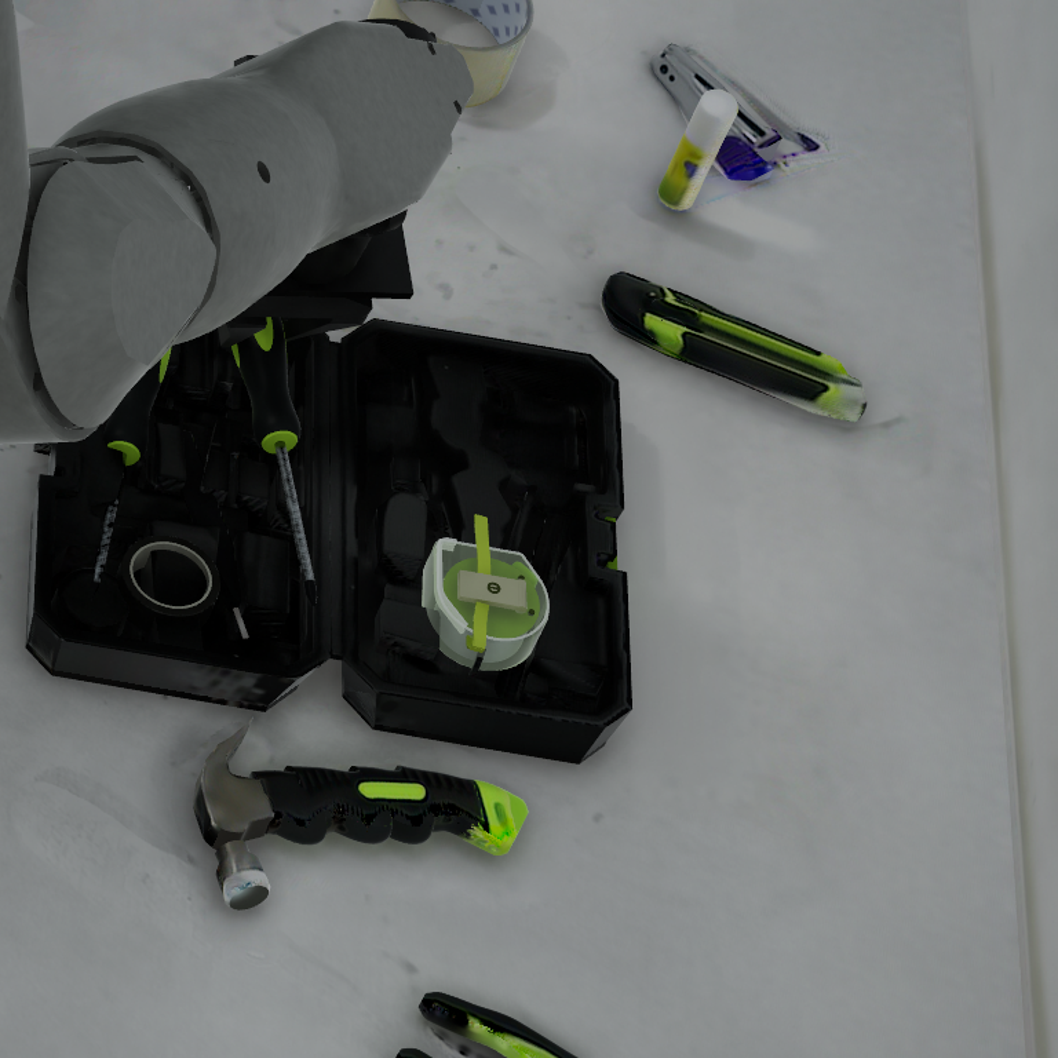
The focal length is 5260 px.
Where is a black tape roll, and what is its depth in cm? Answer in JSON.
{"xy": [138, 616], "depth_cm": 260.2}
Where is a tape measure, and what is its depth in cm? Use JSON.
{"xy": [484, 580], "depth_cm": 265.0}
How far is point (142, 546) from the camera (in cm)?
261.8
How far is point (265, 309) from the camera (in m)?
2.60
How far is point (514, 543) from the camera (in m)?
2.70
